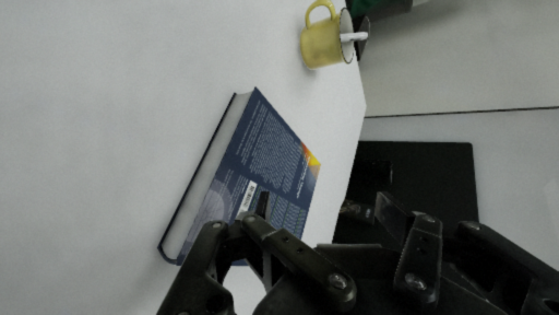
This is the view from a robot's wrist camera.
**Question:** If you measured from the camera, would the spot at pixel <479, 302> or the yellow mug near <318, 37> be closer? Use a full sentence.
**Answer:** Of the yellow mug near <318, 37> and the spot at pixel <479, 302>, the one nearer the lens is the spot at pixel <479, 302>.

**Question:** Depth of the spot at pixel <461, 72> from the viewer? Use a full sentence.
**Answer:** From the viewpoint of this photo, the spot at pixel <461, 72> is 124.0 cm away.

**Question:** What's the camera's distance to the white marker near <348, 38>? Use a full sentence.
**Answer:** From the lens, the white marker near <348, 38> is about 38.3 cm away.

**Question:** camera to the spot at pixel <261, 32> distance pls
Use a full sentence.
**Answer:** The spot at pixel <261, 32> is at a depth of 29.5 cm.

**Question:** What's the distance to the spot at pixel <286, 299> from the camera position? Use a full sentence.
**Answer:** Looking through the camera, the spot at pixel <286, 299> is about 6.3 cm away.

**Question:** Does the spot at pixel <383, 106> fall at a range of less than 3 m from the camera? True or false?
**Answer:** True.

